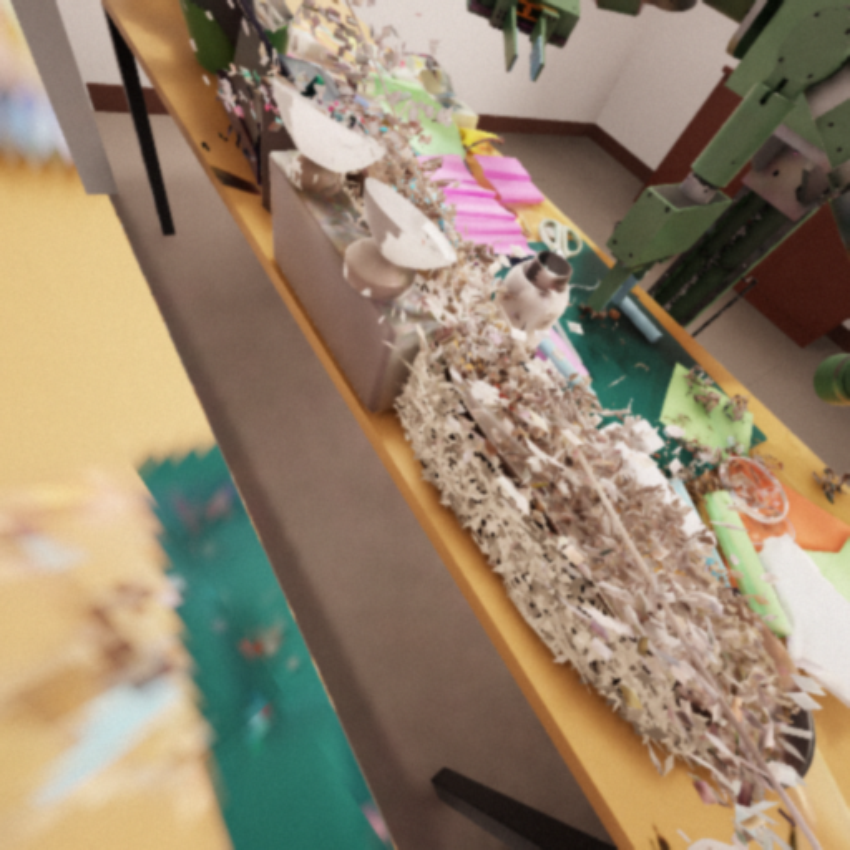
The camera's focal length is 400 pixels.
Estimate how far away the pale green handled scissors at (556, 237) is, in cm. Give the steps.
Real span ~ 8.6 cm
Endpoints: (537, 228), (581, 249)
Apparent span = sqrt((581 - 537)**2 + (249 - 228)**2) = 49 px
Depth = focal length * real span / apparent span = 400 * 8.6 / 49 = 70.2 cm
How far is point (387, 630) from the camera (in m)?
0.987
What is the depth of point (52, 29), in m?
1.122
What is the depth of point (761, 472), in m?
0.536
